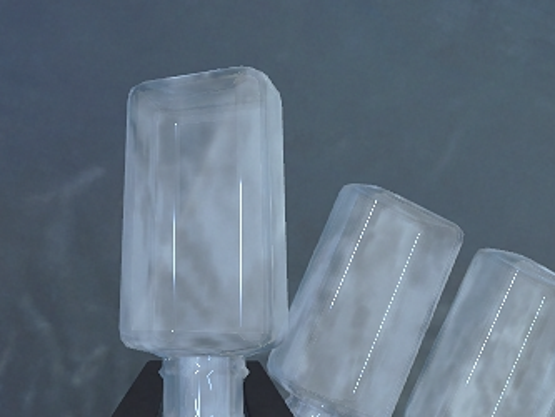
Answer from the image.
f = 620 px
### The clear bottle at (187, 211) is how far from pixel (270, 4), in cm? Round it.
about 8 cm

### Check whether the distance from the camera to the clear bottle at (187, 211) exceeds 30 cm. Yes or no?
no

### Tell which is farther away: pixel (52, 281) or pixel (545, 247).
pixel (545, 247)

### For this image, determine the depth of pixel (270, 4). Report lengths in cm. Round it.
about 18 cm

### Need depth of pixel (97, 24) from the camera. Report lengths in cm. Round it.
about 17 cm

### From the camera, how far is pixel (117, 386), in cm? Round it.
about 17 cm

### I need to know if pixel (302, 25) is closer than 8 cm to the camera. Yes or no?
no

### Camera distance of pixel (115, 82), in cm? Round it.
about 17 cm

